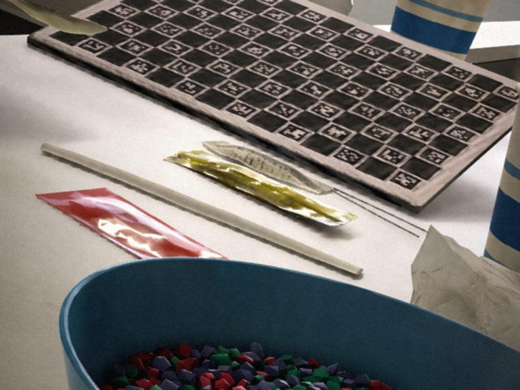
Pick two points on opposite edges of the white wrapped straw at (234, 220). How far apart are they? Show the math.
True span ≈ 17.6 cm
Opposite edges: (42, 144), (361, 271)
Apparent span = √((361 − 42)² + (271 − 144)²) = 343 px
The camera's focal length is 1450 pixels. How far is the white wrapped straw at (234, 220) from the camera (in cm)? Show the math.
Distance = focal length × true span ÷ apparent span = 1450 × 17.6 ÷ 343 = 74.4 cm
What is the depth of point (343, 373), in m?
0.449
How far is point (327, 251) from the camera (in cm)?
73.4
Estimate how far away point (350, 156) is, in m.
0.896
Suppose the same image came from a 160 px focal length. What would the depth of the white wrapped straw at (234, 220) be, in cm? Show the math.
Distance = focal length × true span ÷ apparent span = 160 × 17.6 ÷ 343 = 8.2 cm
